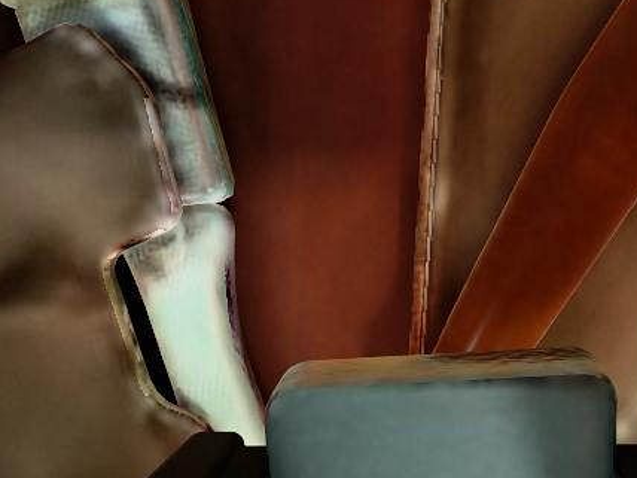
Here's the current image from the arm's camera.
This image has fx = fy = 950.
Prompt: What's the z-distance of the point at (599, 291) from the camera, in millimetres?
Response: 143 millimetres

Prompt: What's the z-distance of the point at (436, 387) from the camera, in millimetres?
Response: 64 millimetres

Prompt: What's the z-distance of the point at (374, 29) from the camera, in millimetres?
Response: 151 millimetres

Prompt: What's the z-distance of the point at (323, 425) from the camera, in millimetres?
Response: 65 millimetres

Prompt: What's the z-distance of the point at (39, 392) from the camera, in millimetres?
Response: 152 millimetres

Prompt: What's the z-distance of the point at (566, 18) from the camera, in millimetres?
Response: 143 millimetres

